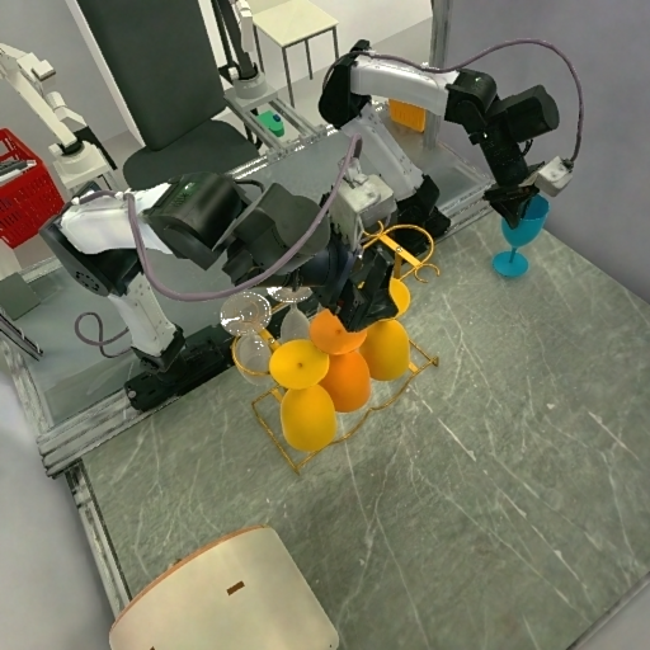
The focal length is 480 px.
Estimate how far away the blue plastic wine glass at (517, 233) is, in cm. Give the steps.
Real span ≈ 6.7 cm
Endpoints: (501, 228), (534, 239)
Span in pixels = √((534 − 501)² + (239 − 228)²) = 35 px
Depth = focal length × real span / span in pixels = 480 × 6.7 / 35 = 91.9 cm
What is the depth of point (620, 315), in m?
0.984
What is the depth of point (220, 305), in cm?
110.3
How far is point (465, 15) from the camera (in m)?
1.058
